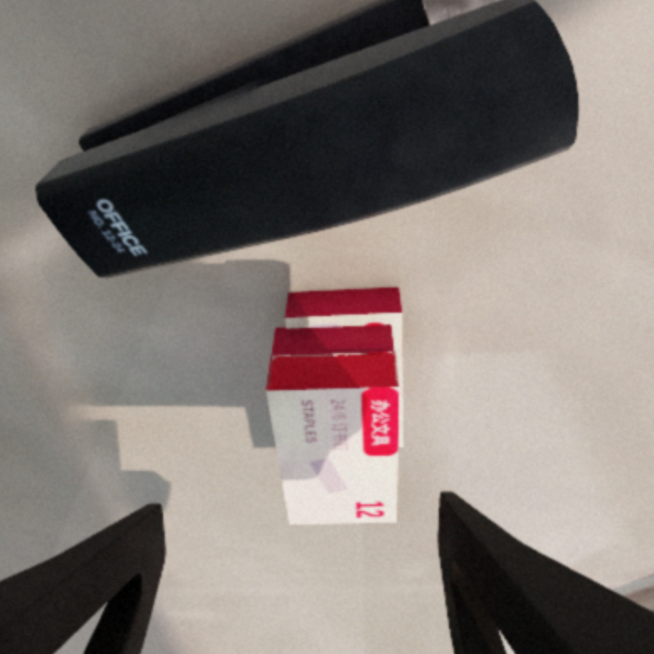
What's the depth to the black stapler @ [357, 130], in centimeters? Approx. 10.1 cm
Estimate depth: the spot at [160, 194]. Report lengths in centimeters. Approx. 12.2 cm
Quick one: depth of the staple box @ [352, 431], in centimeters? Approx. 17.6 cm
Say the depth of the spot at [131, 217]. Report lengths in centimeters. Approx. 12.9 cm
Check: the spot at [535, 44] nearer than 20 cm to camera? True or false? True
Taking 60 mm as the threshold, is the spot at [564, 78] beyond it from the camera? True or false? True
